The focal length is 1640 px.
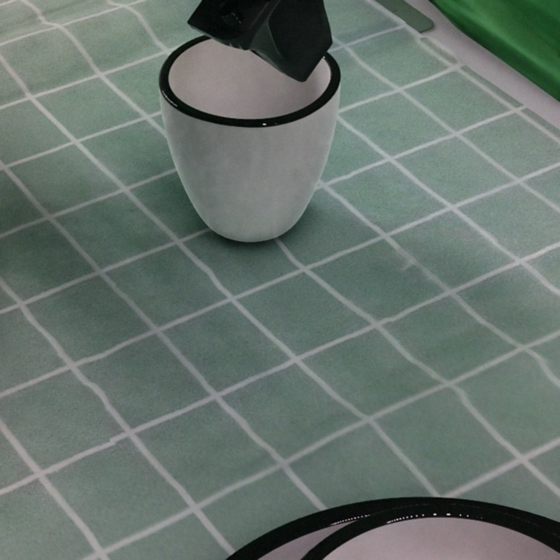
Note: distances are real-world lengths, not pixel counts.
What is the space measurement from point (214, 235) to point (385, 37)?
189 millimetres

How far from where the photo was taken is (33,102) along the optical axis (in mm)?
813

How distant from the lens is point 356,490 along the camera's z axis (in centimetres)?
60.6

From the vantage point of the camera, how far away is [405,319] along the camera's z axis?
0.683 metres

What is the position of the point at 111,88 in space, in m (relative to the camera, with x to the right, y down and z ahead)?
(-0.085, -0.096, 0.823)

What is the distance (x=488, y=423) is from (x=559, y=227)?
0.135 m

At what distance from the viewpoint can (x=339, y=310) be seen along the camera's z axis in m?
0.688

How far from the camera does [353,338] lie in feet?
2.210

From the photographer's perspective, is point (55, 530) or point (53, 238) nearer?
point (55, 530)

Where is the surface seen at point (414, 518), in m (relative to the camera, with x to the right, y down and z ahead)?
(0.042, 0.075, 0.516)

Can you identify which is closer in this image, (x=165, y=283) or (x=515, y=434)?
(x=515, y=434)

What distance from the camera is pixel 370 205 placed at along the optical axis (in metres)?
0.746

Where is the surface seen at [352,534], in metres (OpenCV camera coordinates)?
(0.023, 0.079, 0.510)

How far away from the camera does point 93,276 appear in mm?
705

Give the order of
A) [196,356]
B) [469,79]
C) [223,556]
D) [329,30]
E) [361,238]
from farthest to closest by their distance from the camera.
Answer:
[469,79] > [361,238] > [196,356] > [329,30] > [223,556]

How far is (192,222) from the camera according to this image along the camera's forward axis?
73.6 centimetres

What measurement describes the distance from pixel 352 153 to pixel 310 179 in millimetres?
86

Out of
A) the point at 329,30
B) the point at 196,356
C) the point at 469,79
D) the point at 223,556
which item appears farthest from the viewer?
the point at 469,79

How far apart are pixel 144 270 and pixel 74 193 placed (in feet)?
0.219

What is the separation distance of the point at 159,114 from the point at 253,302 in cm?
15.2

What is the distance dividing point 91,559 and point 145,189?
0.225 m

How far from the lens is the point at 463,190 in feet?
2.477

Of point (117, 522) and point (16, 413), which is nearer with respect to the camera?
point (117, 522)
